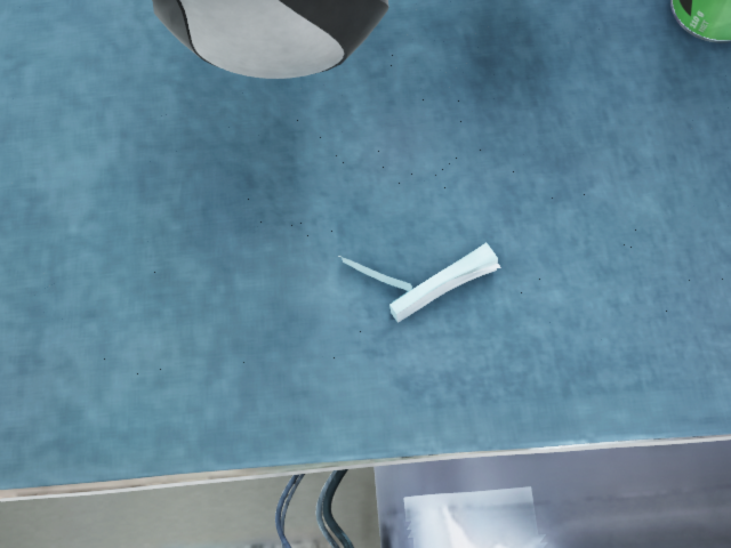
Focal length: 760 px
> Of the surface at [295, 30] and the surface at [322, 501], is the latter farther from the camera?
Yes
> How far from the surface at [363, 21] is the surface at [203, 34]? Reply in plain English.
Roughly 6.6 cm in a straight line.
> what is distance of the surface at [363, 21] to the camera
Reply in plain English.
Its depth is about 31.7 cm.
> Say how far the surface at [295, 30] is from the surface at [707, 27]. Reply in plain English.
Estimated: 37.3 cm.
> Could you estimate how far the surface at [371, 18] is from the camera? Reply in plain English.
The camera is 32.1 cm from the surface at [371, 18].
